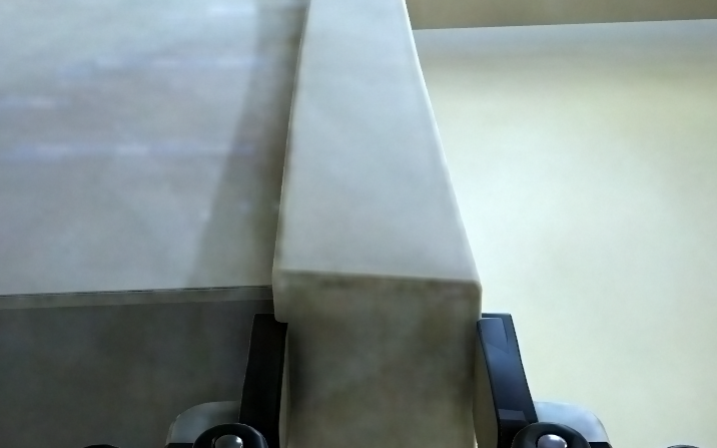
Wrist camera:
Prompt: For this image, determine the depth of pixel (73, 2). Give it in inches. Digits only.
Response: 17.7

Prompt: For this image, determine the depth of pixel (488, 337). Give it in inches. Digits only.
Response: 7.0

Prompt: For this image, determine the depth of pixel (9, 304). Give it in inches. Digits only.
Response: 7.5

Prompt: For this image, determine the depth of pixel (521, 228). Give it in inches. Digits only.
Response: 66.4

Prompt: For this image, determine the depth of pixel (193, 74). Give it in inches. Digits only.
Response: 12.3

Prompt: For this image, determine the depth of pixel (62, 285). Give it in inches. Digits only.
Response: 7.6

